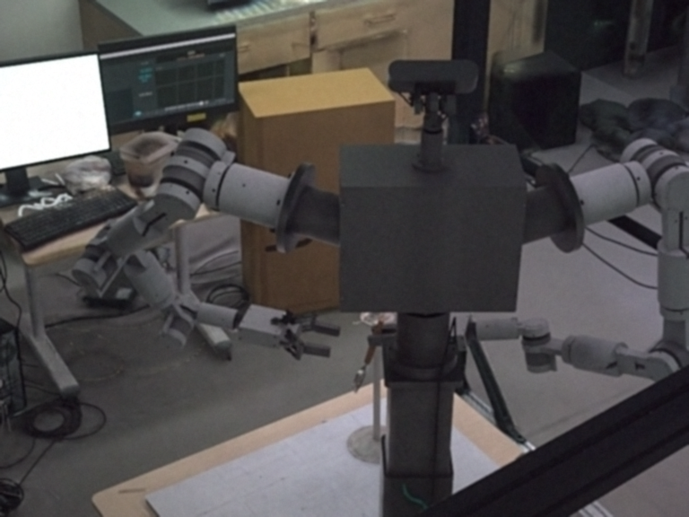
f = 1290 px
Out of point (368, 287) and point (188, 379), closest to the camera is point (368, 287).
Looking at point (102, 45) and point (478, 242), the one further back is point (102, 45).
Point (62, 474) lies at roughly 4.07 m from the camera.
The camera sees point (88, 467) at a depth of 4.10 m.
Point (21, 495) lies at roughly 3.99 m from the camera.
